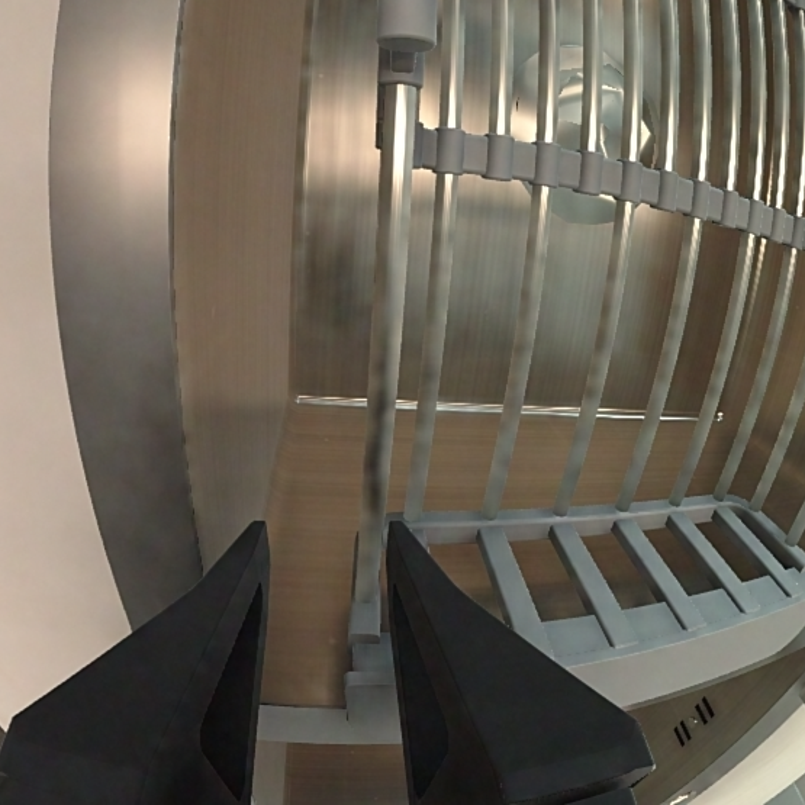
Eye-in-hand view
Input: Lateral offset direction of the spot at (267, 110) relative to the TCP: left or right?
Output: Left for the spot at (267, 110).
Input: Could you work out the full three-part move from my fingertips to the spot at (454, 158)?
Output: 1.4 inches right, 3.3 inches up and 2.0 inches forward, relative to the hand.
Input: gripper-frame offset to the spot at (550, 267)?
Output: 5.4 inches right, 0.9 inches up and 7.8 inches forward, relative to the hand.
